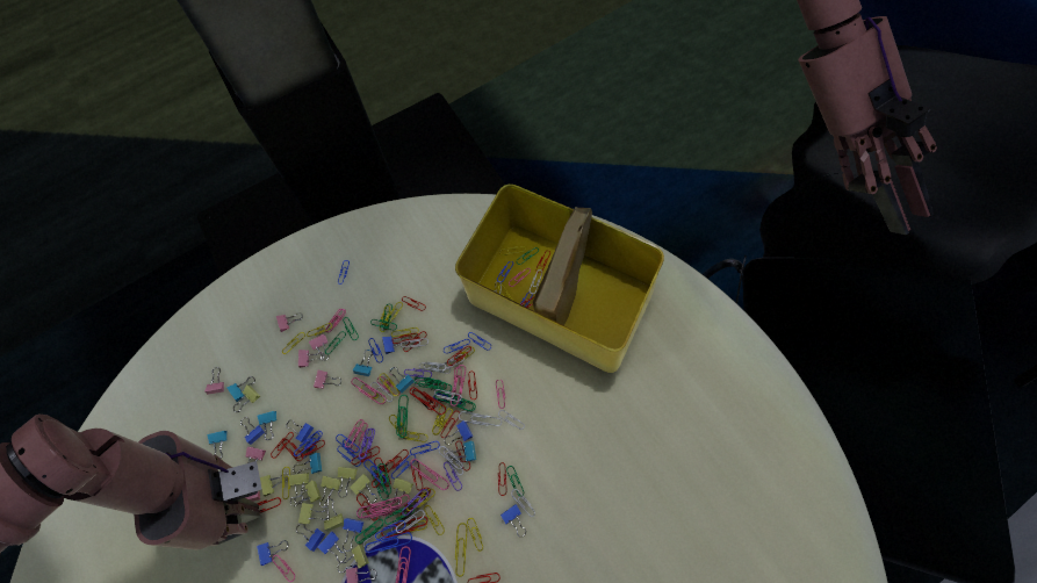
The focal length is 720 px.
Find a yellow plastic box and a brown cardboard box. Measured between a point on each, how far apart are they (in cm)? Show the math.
Yellow plastic box: at (632, 259), depth ≈ 84.4 cm
Brown cardboard box: at (551, 299), depth ≈ 75.4 cm
Offset across the image ≈ 10.5 cm
Depth offset = 84.4 - 75.4 = 9.0 cm
Straight-line distance = √(offset across the image² + depth offset²) = √(10.5² + 9.0²) = 13.8 cm
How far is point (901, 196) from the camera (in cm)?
106.7
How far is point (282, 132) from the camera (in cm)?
90.2
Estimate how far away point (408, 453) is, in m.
0.791
